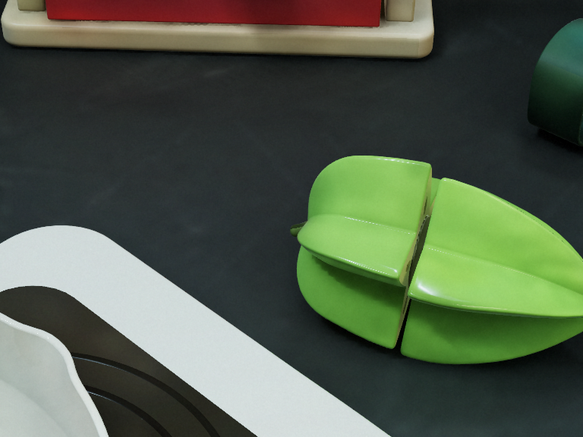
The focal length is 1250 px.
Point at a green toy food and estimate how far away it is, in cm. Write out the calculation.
Pixel: (348, 235)
Edges: (334, 323), (378, 156)
Size in the image = √((378 − 334)² + (323 − 156)²) = 173 px
Actual size ≈ 4.7 cm
Distance from the camera = focal length × actual size ÷ size in the image = 1250 × 4.7 ÷ 173 = 34.0 cm
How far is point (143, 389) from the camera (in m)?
0.273
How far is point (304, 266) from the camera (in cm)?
32.7
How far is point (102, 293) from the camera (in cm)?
29.6
